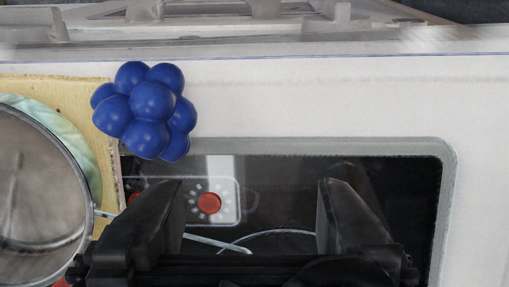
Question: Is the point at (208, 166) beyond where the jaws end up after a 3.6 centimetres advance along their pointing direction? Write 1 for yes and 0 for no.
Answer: 1

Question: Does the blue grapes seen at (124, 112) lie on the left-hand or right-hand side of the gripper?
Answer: To bring the tool in line with the blue grapes seen at (124, 112), nudge it left.

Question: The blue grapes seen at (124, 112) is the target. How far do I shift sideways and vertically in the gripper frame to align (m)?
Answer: The in-plane displacement from the gripper axis to the blue grapes seen at (124, 112) amounts to 0.048 metres left and 0.029 metres up.

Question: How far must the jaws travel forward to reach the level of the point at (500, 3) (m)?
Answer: Projected onto the approach axis, the distance from the fingertips to the point at (500, 3) comes to 0.310 metres.

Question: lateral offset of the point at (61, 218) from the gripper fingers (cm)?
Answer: In the left-right direction, the point at (61, 218) is displaced from the claw by 9.6 centimetres left.

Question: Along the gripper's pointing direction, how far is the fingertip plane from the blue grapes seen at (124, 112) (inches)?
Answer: The along-axis distance from the fingertips to the blue grapes seen at (124, 112) works out to 0.7 inches.

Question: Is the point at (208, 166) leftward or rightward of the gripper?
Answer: Compared with the jaws, the point at (208, 166) is off to the left.

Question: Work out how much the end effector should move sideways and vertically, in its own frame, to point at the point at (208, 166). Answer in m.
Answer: The sideways and vertical offset from the gripper's axis to the point at (208, 166) is 0.020 metres left and 0.011 metres down.

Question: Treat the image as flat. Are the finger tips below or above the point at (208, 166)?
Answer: In the image, the finger tips are below the point at (208, 166).

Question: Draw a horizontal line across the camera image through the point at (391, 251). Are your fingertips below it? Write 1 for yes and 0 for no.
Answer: 0.

